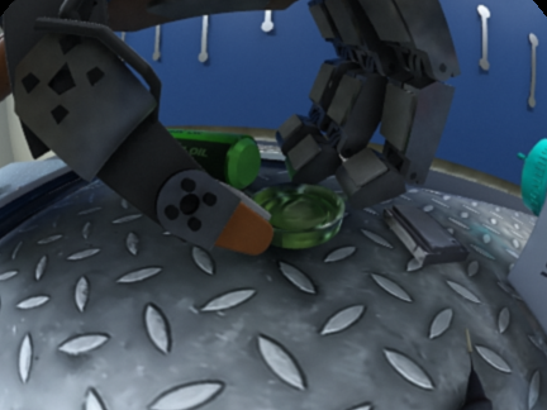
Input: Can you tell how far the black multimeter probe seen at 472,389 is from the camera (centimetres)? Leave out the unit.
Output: 3.9
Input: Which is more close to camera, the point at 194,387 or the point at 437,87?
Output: point at 194,387
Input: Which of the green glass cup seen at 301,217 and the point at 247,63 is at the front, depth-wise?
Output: green glass cup seen at 301,217
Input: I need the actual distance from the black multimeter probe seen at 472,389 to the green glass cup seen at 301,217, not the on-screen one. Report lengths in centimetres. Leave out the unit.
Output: 11.3
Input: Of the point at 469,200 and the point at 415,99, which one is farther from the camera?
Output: point at 469,200
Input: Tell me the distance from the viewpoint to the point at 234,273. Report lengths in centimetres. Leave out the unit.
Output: 10.7
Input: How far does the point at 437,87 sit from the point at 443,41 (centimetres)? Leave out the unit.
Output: 2.5
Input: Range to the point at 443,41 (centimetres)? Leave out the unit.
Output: 6.9
